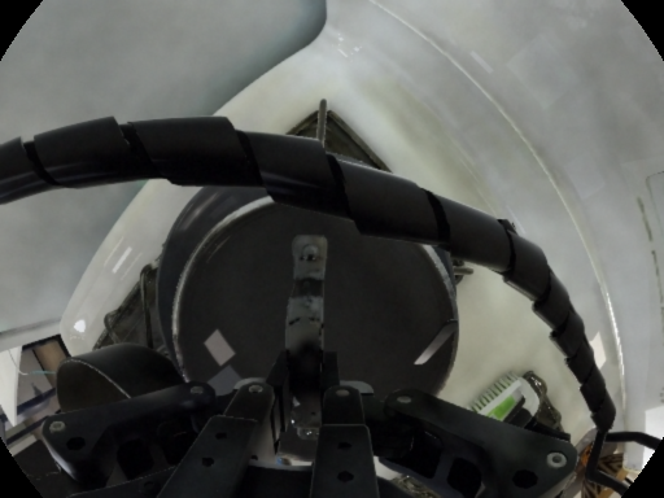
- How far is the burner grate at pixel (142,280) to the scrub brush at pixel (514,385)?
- Around 0.399 m
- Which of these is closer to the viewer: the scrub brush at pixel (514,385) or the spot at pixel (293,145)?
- The spot at pixel (293,145)
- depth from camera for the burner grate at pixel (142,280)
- Around 0.200 m
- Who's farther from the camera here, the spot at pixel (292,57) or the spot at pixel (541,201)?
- The spot at pixel (292,57)
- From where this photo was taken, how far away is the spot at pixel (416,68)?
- Around 0.188 m
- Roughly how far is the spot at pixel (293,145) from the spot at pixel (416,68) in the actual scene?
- Around 0.227 m
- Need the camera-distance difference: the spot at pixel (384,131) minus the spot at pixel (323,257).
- Around 0.113 m
